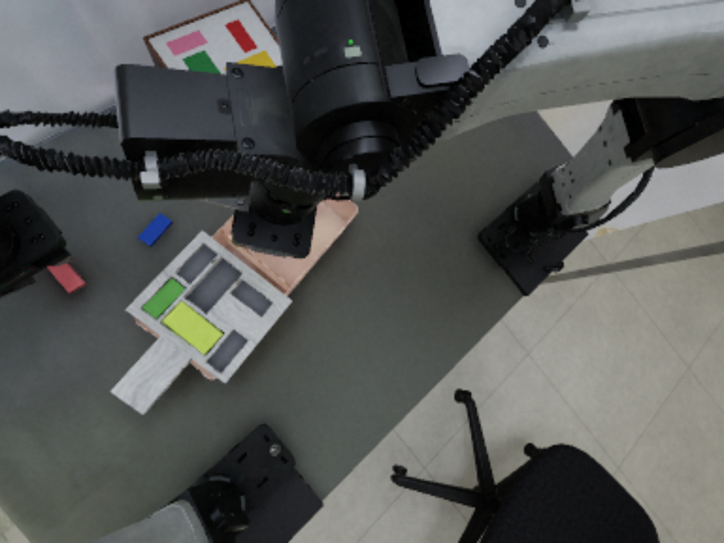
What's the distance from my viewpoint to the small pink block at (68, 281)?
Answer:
About 44 centimeters.
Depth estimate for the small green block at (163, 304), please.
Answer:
About 39 centimeters.
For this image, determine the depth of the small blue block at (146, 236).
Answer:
About 46 centimeters.
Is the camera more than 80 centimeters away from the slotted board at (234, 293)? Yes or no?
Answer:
No.
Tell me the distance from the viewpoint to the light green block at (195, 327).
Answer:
About 39 centimeters.
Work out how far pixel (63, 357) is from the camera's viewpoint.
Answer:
About 43 centimeters.
